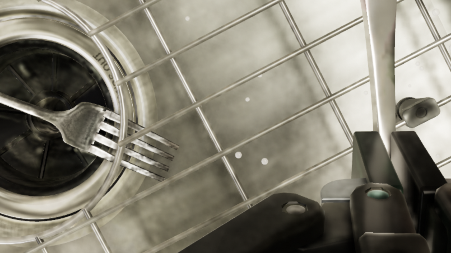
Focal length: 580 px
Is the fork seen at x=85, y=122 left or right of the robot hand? Left
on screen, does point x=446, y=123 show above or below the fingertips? Above
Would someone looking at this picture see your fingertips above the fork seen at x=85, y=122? No
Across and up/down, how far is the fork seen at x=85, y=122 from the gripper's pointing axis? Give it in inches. 5.2 inches to the left, then 1.6 inches down
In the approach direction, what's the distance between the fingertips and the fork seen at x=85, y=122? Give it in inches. 5.4 inches
